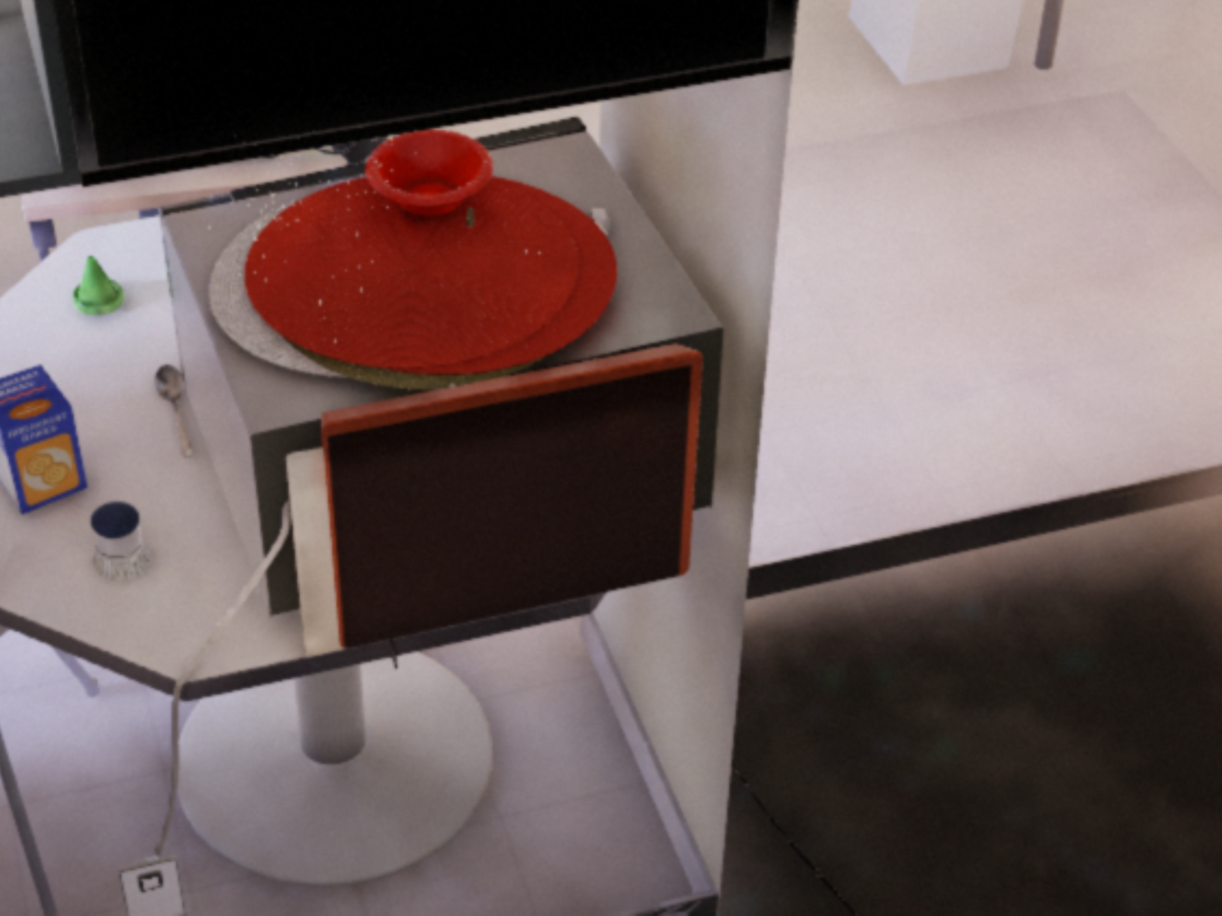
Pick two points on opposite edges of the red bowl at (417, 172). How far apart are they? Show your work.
Physical size: about 14.8 cm
Endpoints: (366, 172), (492, 172)
Apparent size = 492 - 366 = 126 px
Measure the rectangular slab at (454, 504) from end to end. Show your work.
Physical size: about 46.4 cm
Endpoints: (293, 539), (696, 453)
Apparent size = sqrt((696 - 293)^2 + (539 - 453)^2) = 412 px
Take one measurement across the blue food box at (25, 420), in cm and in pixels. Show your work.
Physical size: about 16.6 cm
Endpoints: (10, 373), (53, 501)
Apparent size = sqrt((53 - 10)^2 + (501 - 373)^2) = 135 px
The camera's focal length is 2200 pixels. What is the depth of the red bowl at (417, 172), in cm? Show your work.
Distance from the camera = focal length * physical size / apparent size = 2200 * 14.8 / 126 = 258.4 cm
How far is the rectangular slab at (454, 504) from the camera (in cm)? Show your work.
Distance from the camera = focal length * physical size / apparent size = 2200 * 46.4 / 412 = 247.8 cm
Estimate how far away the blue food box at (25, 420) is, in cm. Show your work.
Distance from the camera = focal length * physical size / apparent size = 2200 * 16.6 / 135 = 270.5 cm
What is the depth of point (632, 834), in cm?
322.0
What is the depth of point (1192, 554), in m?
3.66
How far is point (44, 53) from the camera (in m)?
1.94
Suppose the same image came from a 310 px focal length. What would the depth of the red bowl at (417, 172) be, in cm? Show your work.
Distance from the camera = focal length * physical size / apparent size = 310 * 14.8 / 126 = 36.4 cm
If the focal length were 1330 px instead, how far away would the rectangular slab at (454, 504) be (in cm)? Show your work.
Distance from the camera = focal length * physical size / apparent size = 1330 * 46.4 / 412 = 149.8 cm
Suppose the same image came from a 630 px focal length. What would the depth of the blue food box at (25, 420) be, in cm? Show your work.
Distance from the camera = focal length * physical size / apparent size = 630 * 16.6 / 135 = 77.5 cm
